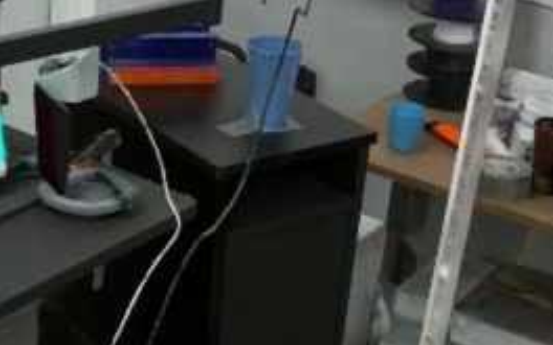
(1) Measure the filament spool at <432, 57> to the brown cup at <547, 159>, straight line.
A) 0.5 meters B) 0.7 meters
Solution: A
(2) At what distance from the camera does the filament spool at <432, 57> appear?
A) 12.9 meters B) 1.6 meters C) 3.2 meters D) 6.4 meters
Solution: C
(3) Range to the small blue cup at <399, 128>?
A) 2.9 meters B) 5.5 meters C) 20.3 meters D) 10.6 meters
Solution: A
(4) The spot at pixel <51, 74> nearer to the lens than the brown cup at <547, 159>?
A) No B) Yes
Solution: B
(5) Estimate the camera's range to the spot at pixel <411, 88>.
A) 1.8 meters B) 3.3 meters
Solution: B
